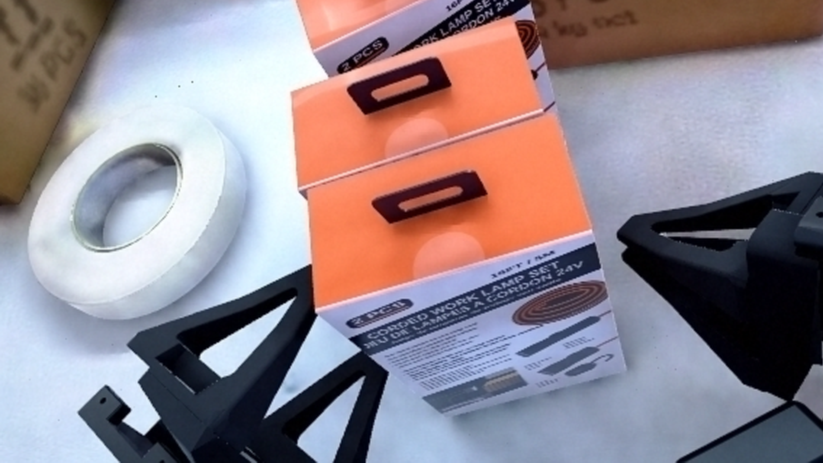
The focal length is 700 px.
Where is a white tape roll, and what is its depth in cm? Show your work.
Position in the image: (208, 215)
Edge pixels: (56, 297), (221, 132)
Apparent size = sqrt((221 - 56)**2 + (297 - 132)**2) = 233 px
True size ~ 15.4 cm
Depth = focal length * true size / apparent size = 700 * 15.4 / 233 = 46.3 cm
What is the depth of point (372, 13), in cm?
32.1
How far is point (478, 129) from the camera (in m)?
0.272
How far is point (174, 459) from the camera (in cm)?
24.0
